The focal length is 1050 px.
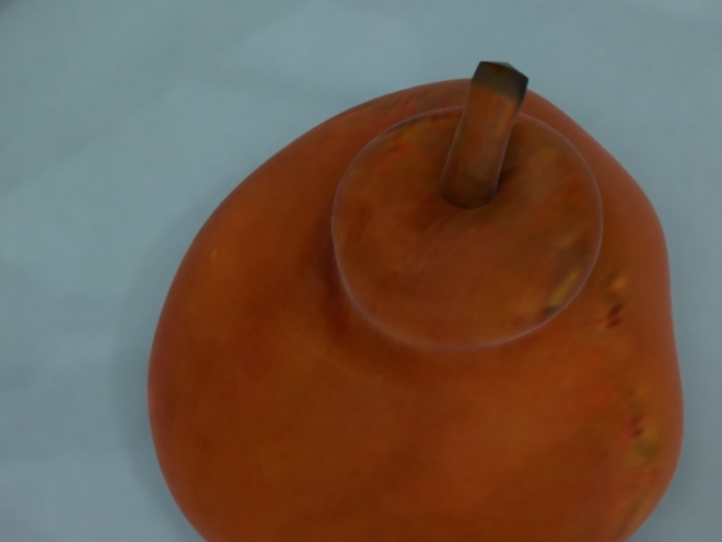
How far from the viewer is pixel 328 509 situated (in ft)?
0.475

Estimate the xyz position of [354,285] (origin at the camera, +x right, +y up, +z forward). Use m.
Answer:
(-0.001, -0.002, 0.131)

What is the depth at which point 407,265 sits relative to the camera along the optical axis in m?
0.126

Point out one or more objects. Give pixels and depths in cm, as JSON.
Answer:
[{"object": "orange", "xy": [316, 390], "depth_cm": 14.3}]

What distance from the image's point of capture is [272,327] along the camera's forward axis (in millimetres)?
147

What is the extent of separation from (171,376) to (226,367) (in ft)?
0.043

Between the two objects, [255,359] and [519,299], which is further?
[255,359]

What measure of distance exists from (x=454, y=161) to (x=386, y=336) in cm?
2.4

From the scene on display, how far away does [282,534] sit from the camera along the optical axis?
0.149 meters

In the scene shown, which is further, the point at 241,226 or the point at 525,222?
the point at 241,226

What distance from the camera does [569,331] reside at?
143mm

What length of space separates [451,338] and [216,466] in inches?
1.75

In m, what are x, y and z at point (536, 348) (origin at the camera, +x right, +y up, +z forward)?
(0.023, -0.010, 0.139)

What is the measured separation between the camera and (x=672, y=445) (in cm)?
15.9

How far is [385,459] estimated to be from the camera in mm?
141

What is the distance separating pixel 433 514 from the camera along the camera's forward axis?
142 mm
